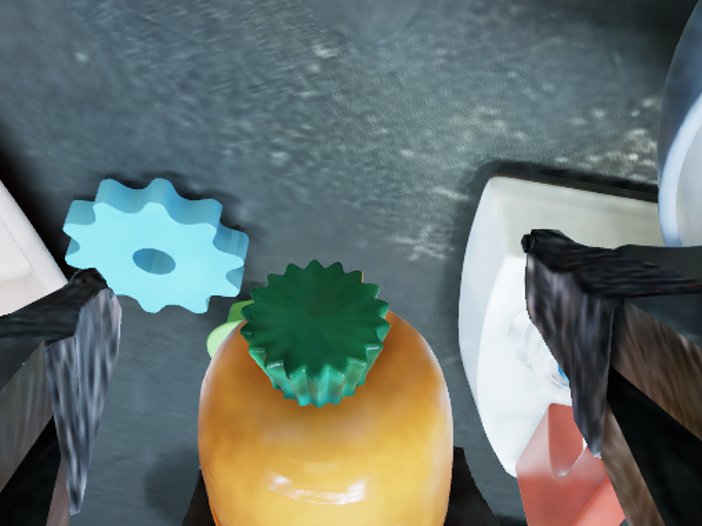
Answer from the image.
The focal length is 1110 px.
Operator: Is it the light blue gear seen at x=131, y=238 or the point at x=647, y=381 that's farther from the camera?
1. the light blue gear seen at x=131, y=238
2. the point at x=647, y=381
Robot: 1. the light blue gear seen at x=131, y=238
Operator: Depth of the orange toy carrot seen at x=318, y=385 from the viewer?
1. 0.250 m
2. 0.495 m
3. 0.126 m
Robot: 3. 0.126 m
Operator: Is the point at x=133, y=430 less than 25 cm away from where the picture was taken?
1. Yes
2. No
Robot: 2. No
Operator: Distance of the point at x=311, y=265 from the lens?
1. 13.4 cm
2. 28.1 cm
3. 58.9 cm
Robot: 1. 13.4 cm
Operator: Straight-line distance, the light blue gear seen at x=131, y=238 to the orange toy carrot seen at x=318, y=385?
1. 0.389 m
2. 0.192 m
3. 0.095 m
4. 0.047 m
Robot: 2. 0.192 m
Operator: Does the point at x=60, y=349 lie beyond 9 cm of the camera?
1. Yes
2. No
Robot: 1. Yes
